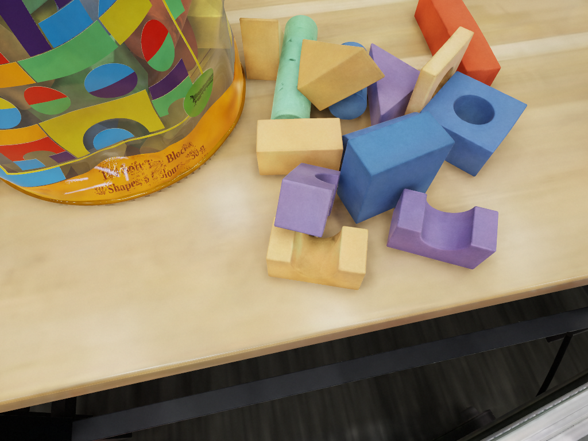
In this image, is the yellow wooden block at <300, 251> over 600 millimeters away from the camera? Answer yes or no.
no
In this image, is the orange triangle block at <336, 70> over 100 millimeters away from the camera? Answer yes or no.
yes
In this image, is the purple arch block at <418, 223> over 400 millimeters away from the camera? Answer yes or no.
no
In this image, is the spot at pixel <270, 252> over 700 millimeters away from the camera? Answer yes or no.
no
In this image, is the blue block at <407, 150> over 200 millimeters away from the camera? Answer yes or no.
yes
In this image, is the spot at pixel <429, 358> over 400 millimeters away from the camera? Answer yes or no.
yes
